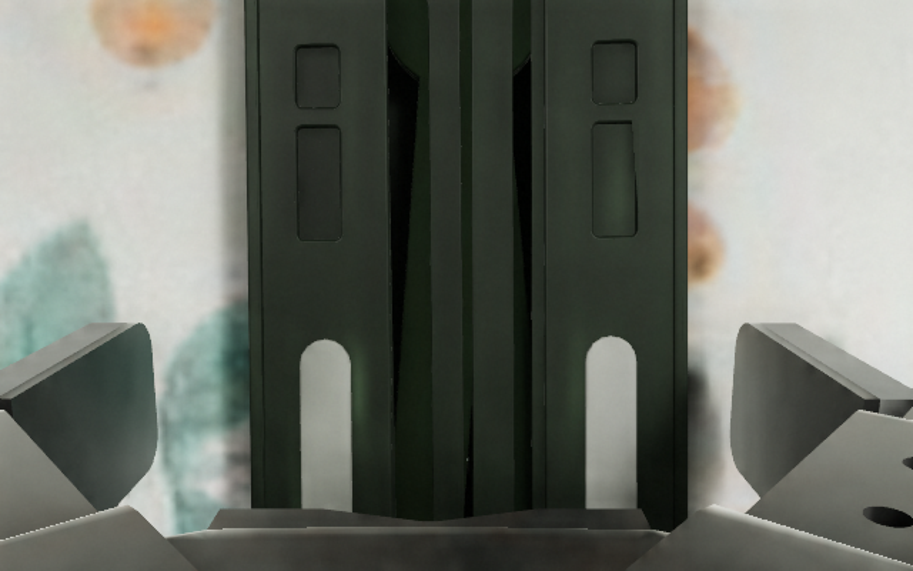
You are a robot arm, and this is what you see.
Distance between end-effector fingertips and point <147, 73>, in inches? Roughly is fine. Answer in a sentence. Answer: Point <147, 73> is located 3 inches from the end effector's fingertips.
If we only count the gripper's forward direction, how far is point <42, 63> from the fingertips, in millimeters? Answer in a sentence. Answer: The along-axis distance from the fingertips to point <42, 63> works out to 17 millimeters.
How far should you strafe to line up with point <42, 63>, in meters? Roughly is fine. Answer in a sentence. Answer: The left/right gap between the gripper fingers and point <42, 63> measures 0.07 meters left.
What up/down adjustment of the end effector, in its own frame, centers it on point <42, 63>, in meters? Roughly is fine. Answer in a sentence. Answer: The gripper's vertical error to point <42, 63>, expressed in its own frame, is 0.05 meters up.
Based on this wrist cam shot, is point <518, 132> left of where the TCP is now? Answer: nope
